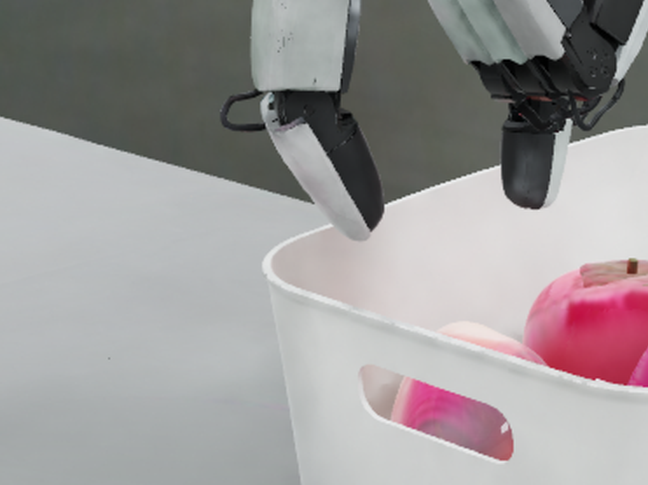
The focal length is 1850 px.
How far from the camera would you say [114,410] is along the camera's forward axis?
0.784 m

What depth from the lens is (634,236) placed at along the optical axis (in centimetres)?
83.9

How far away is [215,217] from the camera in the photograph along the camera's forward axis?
3.420 feet

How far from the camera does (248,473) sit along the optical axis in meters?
0.720

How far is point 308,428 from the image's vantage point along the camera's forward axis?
0.662 metres

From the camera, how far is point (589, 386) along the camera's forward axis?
1.808 feet

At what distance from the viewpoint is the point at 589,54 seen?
55.8 cm

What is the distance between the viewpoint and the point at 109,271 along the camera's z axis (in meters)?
0.959

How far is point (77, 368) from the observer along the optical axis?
83.1 centimetres

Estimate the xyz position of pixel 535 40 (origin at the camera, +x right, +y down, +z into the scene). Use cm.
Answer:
(6.3, -6.0, 55.2)
